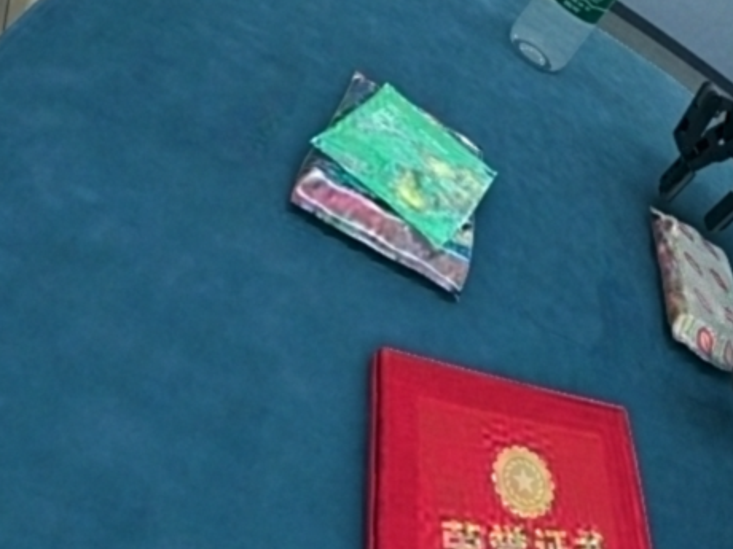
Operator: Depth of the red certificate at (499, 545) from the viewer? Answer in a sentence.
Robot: That's 10.5in.
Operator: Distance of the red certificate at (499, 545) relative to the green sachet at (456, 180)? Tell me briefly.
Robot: 8.2in
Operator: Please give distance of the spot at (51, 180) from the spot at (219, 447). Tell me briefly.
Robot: Estimated: 5.5in.
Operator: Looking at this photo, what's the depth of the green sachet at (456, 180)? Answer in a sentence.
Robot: That's 15.4in.
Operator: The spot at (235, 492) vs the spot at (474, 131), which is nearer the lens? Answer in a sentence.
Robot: The nearer one is the spot at (235, 492).
